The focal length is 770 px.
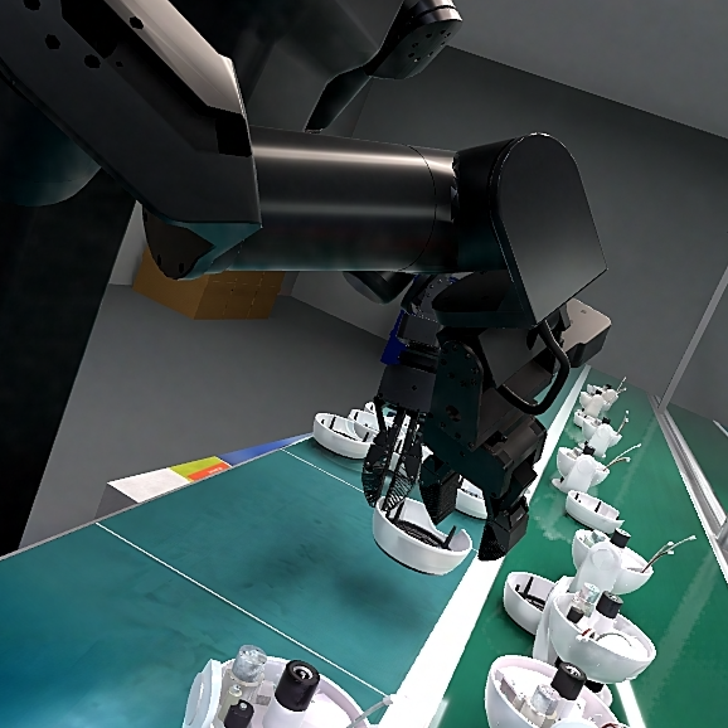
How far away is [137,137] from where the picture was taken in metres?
0.30

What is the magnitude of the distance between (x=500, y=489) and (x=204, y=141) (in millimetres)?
363

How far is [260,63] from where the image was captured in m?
0.62

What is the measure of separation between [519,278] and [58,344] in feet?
1.79

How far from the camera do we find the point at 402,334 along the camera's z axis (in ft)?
2.62

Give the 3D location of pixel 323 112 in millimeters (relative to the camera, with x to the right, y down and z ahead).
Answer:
(-53, -327, 999)

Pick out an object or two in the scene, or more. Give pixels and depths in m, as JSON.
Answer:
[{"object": "white cover", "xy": [326, 433], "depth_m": 1.318}]

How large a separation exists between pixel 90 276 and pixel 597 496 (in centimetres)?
137.3

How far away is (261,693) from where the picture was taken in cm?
51.6

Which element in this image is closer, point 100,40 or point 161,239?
point 100,40

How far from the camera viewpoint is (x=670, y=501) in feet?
6.85

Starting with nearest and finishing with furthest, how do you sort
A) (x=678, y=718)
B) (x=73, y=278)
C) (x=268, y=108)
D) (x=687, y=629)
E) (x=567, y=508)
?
(x=268, y=108)
(x=73, y=278)
(x=678, y=718)
(x=687, y=629)
(x=567, y=508)

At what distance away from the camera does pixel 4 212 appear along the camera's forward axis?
2.283 feet

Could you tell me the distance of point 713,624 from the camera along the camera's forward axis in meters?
1.27

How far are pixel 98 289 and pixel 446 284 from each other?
38.4 centimetres

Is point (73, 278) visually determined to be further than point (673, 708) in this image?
No

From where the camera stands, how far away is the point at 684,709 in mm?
927

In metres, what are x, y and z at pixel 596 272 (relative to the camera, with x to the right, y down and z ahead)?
(0.142, -0.056, 0.471)
